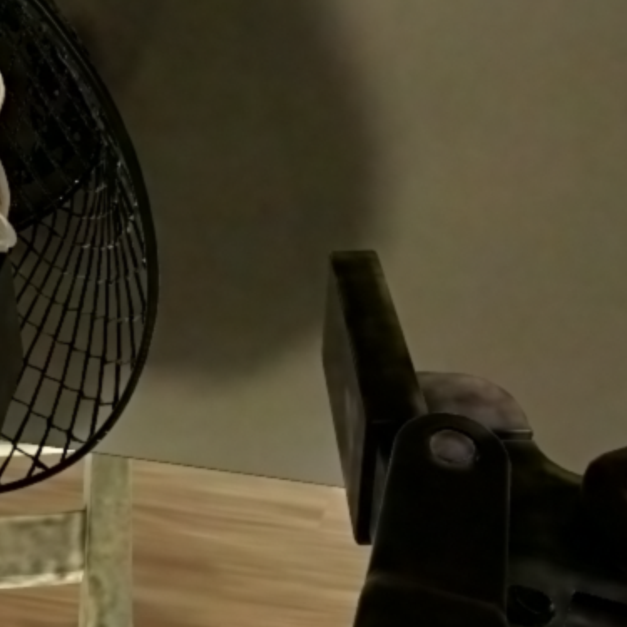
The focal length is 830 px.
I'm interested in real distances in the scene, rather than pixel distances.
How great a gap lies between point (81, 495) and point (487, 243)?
1468 mm

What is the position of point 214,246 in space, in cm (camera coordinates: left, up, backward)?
(3.6, 2.5, -30.2)

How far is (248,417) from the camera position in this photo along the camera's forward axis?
351 millimetres

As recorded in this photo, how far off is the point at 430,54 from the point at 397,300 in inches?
3.80

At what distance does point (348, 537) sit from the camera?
1770mm

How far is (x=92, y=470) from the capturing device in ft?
1.765

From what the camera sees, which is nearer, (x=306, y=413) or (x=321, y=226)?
(x=321, y=226)

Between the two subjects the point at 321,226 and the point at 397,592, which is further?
the point at 321,226

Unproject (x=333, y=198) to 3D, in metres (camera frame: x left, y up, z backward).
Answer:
(-0.007, 0.041, -0.296)

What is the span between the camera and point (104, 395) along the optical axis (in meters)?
0.337

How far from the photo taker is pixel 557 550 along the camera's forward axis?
89mm

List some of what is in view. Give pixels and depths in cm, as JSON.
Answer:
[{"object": "black wire basket", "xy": [102, 102], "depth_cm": 15.3}]

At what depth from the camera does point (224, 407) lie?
34.6 centimetres

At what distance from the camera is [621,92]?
0.935ft

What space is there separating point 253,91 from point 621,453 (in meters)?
0.204

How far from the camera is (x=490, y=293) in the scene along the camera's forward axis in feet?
1.073

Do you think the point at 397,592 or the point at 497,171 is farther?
the point at 497,171

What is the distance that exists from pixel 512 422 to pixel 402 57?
0.631 ft
